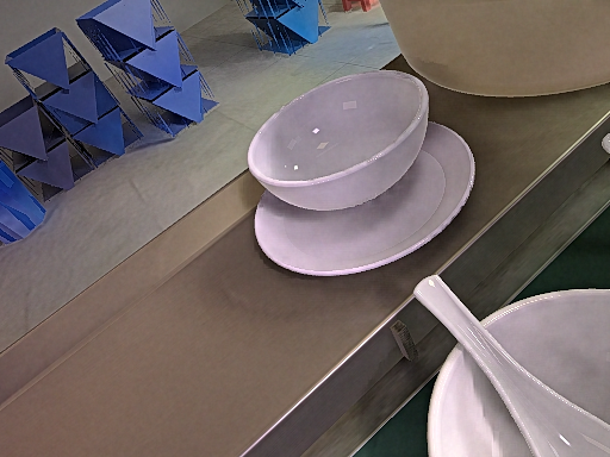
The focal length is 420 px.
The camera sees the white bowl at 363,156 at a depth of 0.293 m.
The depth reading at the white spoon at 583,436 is 0.156 m.
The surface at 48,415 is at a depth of 0.255 m.
